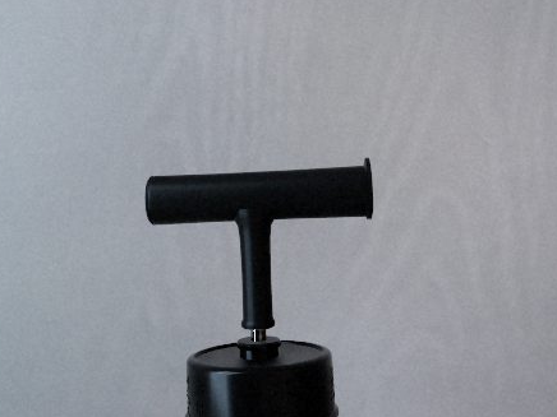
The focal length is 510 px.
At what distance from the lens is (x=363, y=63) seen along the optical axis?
299 mm

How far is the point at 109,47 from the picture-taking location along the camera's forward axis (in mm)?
293

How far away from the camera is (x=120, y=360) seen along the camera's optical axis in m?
0.286

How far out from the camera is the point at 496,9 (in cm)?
30.4

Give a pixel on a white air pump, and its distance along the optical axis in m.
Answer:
[226,390], 0.114 m

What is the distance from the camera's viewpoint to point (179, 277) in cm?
29.0

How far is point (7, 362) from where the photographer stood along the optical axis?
0.284 m

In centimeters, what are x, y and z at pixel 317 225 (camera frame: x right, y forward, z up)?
(2.2, 29.4, -1.0)

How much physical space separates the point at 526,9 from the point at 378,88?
0.099 meters

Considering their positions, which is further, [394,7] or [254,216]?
[394,7]

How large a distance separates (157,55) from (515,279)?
244 millimetres

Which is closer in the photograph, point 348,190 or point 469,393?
point 348,190

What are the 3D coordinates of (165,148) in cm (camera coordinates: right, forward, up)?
(-6.5, 29.2, 3.4)

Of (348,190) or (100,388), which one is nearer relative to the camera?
(348,190)

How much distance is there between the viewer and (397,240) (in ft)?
0.971

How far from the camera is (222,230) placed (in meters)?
0.292

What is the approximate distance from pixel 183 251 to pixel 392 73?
159 millimetres

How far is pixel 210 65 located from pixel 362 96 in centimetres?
9.0
